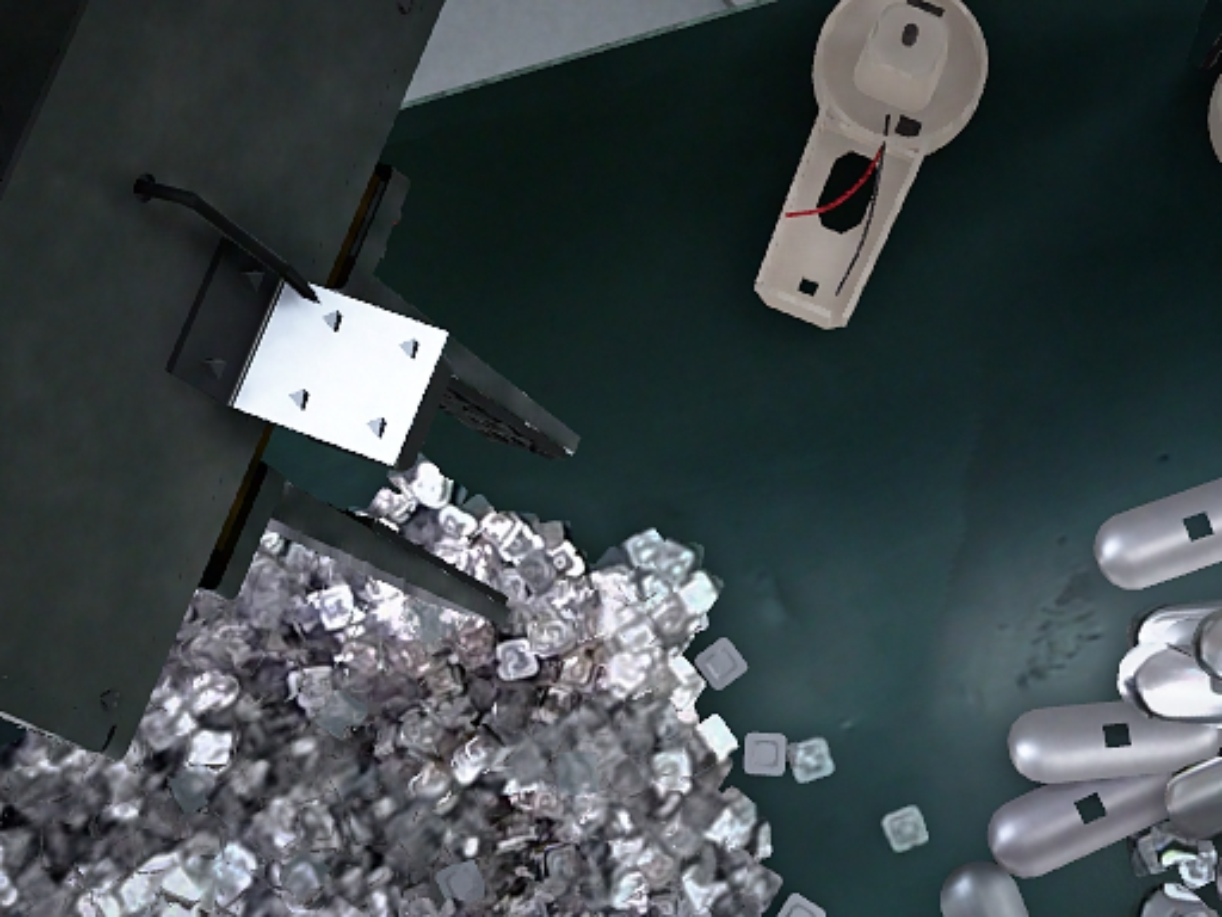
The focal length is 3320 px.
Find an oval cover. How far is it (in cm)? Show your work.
Pixel: (1151, 667)
Opposite edges: (1167, 720), (1176, 644)
Size in pixels = √((1176 − 1167)² + (720 − 644)²) = 77 px
Physical size ≈ 2.0 cm
Depth = focal length × physical size ÷ size in pixels = 3320 × 2.0 ÷ 77 = 86.2 cm
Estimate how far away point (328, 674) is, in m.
0.826
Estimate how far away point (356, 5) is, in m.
0.630
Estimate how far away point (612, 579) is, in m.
0.843
